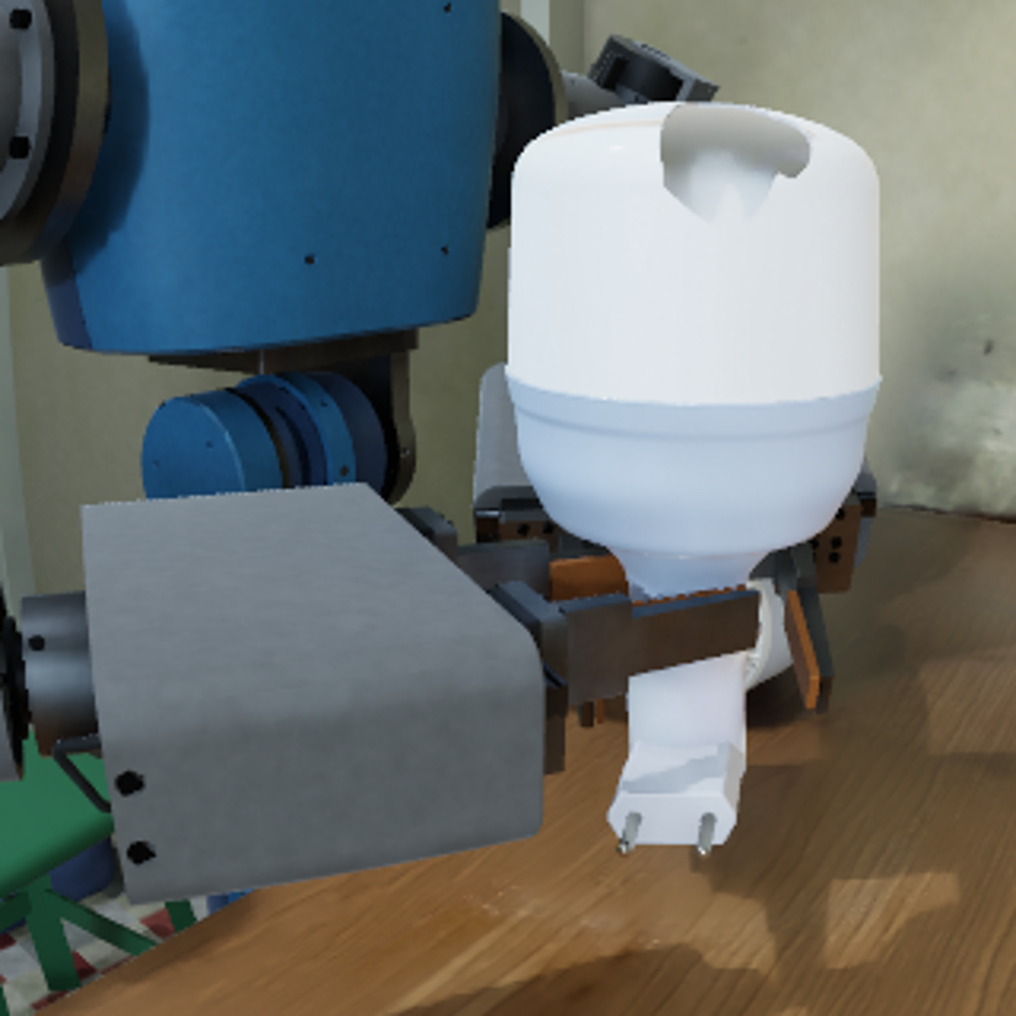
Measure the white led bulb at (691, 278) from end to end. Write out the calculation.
Actual size ≈ 13.0 cm
Endpoints: (689, 101), (697, 590)
Size in pixels = √((697 − 689)² + (590 − 101)²) = 489 px
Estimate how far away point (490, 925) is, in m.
0.40
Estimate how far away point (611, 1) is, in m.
1.07
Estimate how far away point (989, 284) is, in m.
0.92
